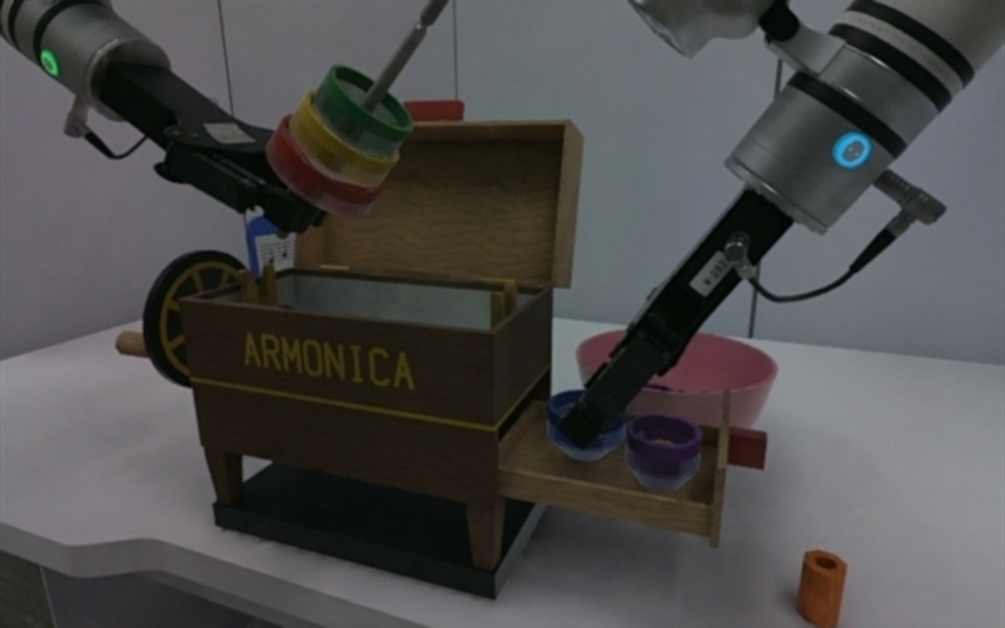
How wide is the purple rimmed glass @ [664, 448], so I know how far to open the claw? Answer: about 0.037 m
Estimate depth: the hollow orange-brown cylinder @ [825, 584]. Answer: about 0.314 m
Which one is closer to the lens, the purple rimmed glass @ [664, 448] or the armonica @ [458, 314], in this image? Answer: the purple rimmed glass
